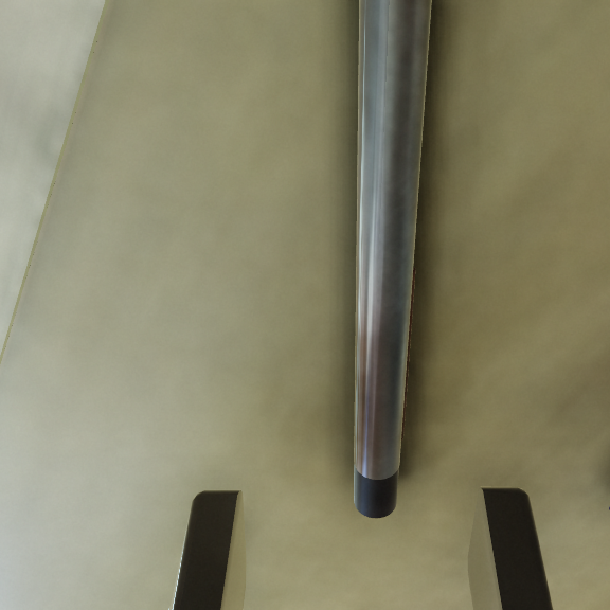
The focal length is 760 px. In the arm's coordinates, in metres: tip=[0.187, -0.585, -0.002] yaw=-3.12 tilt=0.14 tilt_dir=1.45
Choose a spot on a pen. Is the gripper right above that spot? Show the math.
Pen: pixel (376, 492)
Where the gripper would land: (356, 488)
Gap right in the image ≈ 0.003 m
Gap up in the image ≈ 0.002 m
Image right, in the arm's axes = (cos(yaw), sin(yaw)) = (cos(-3.12), sin(-3.12)) = (-1.000, -0.022)
Image up, in the arm's axes = (-sin(yaw), cos(yaw)) = (0.022, -1.000)
Move = gap right × image right + gap up × image up = 0.003 × (-1.000, -0.022) + 0.002 × (0.022, -1.000) = (-0.003, -0.002) m
Goal = tip + move = (0.187, -0.585) + (-0.003, -0.002) = (0.184, -0.587) m
Distance to move = √((-0.003)² + (-0.002)²) = 0.004 m
Lined up (within 0.02 m)? 0.004 < 0.02, so yes
